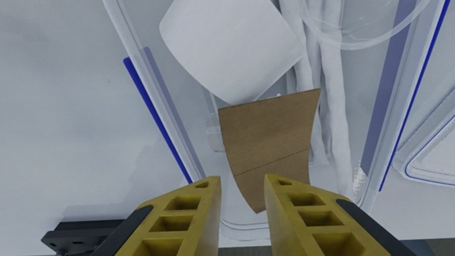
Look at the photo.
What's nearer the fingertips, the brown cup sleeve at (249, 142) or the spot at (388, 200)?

the brown cup sleeve at (249, 142)

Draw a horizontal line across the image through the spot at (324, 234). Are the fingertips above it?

yes

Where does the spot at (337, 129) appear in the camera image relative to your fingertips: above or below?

above

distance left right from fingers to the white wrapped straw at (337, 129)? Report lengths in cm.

right 6.5 cm

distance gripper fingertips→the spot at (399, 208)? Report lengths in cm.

approximately 27.5 cm

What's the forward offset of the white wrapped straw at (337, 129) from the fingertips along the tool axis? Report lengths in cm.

approximately 4.1 cm

